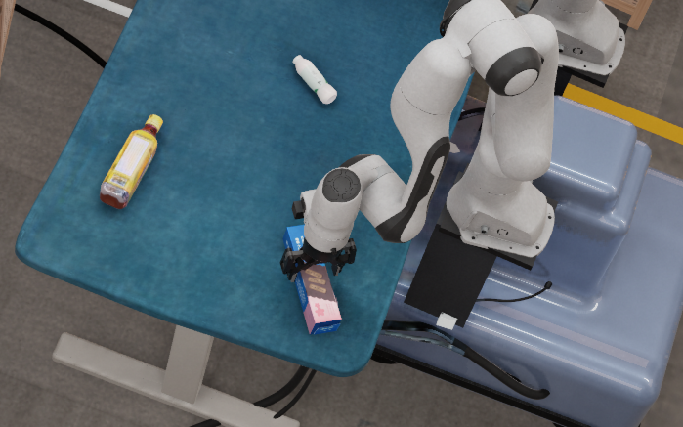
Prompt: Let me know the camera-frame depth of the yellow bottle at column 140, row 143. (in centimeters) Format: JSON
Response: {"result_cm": 428}

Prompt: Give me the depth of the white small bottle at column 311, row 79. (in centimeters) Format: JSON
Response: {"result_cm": 446}

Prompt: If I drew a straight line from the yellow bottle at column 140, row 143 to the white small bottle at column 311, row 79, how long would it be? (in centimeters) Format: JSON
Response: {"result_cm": 41}

